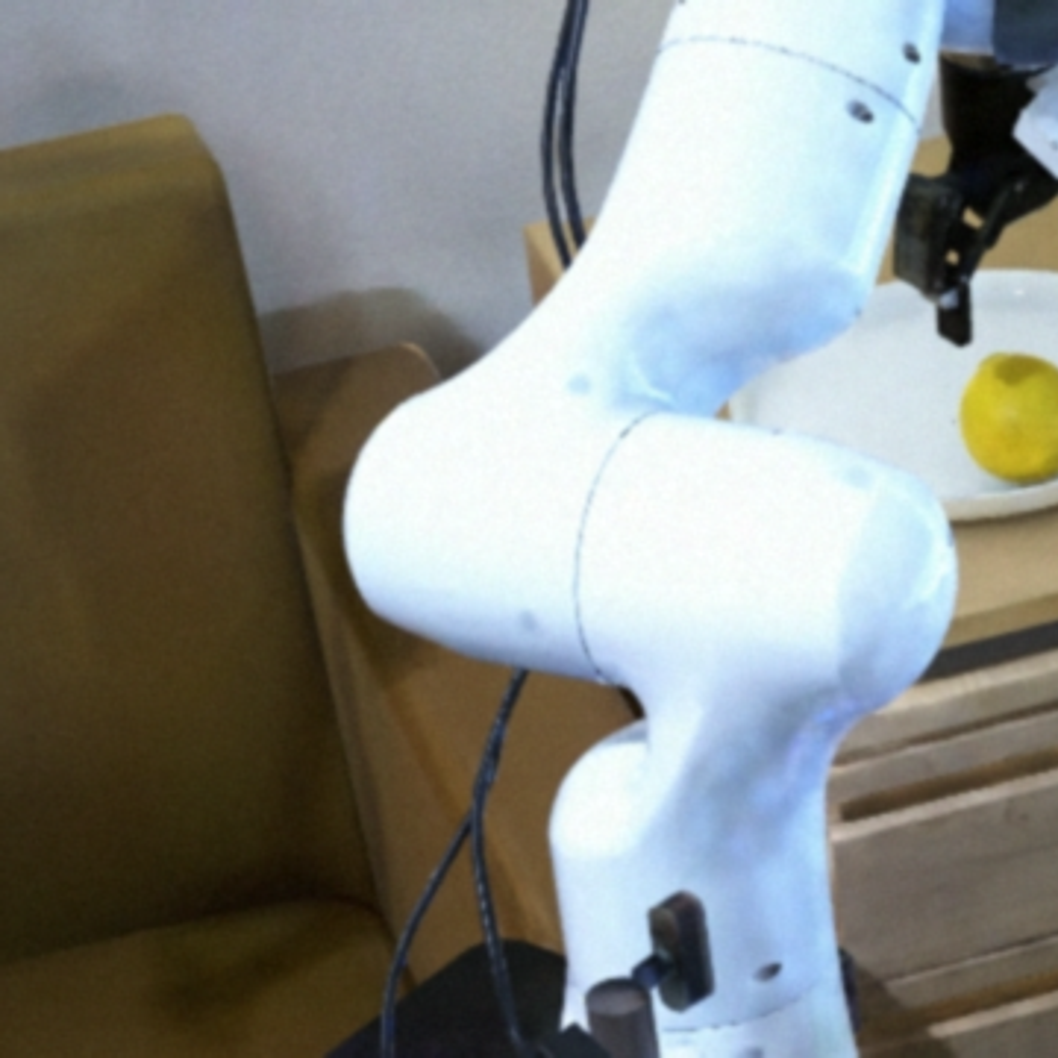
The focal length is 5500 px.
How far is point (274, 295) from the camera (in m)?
3.491
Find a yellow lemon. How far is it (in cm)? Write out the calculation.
Location: (1038, 415)
Opposite edges: (1022, 352), (1022, 484)
Size in pixels = 484 - 352 = 132 px
Physical size ≈ 7.1 cm
Distance from the camera = focal length × physical size / size in pixels = 5500 × 7.1 / 132 = 295.8 cm
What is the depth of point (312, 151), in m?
3.455
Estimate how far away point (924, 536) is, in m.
2.093
